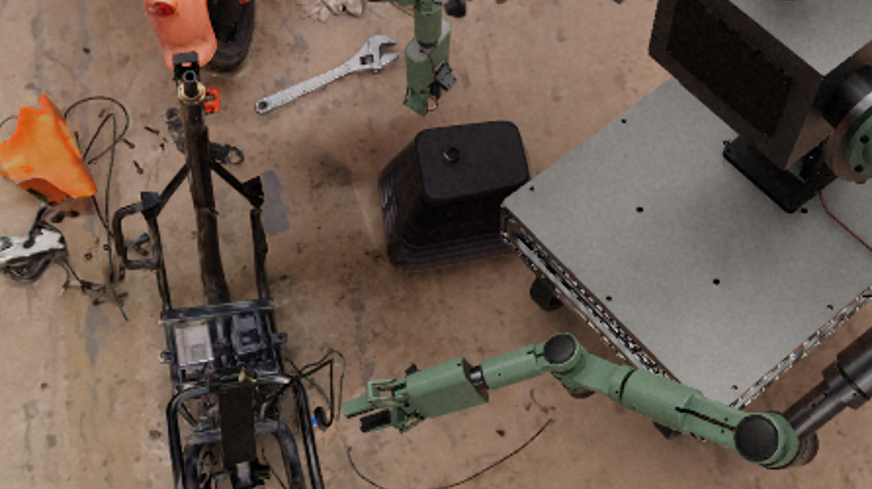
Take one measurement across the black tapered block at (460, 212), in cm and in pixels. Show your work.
True size ≈ 28.9 cm
Edge pixels: (448, 125), (467, 261)
Apparent size = √((467 - 448)² + (261 - 125)²) = 137 px
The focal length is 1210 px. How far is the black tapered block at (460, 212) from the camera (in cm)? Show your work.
Depth = focal length × true size / apparent size = 1210 × 28.9 / 137 = 255.2 cm
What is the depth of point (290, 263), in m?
2.563
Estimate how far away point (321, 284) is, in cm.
253.4
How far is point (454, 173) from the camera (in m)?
2.393
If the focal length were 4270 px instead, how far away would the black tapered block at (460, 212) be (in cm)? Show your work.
Depth = focal length × true size / apparent size = 4270 × 28.9 / 137 = 900.8 cm
